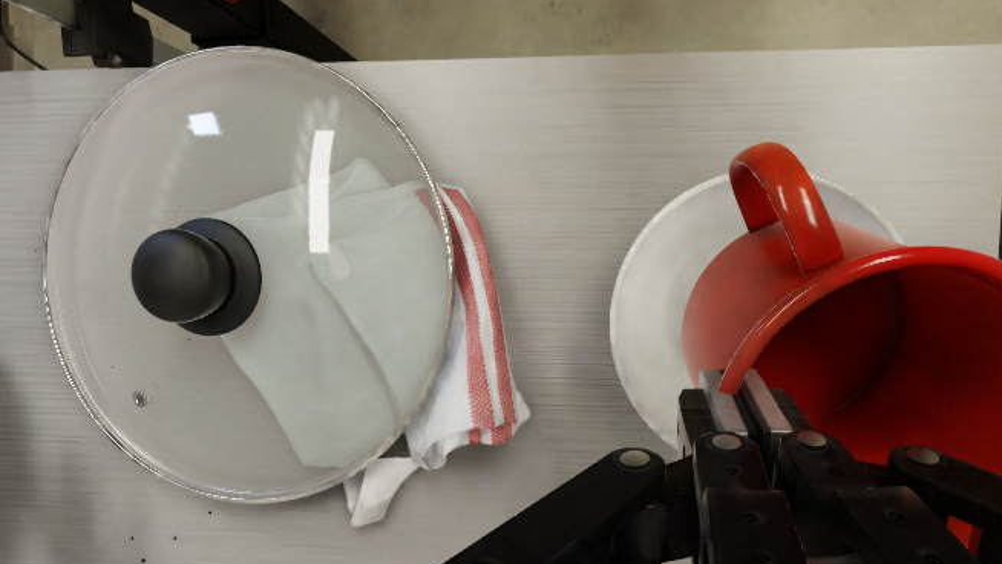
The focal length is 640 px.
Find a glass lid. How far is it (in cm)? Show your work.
Pixel: (218, 353)
Opposite edges: (248, 45), (248, 502)
Span in the image = 502 - 45 = 457 px
Physical span ~ 24.5 cm
Distance from the camera = focal length * physical span / span in the image = 640 * 24.5 / 457 = 34.3 cm
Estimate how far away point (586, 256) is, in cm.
34.8
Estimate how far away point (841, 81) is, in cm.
32.9
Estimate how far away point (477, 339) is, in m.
0.312
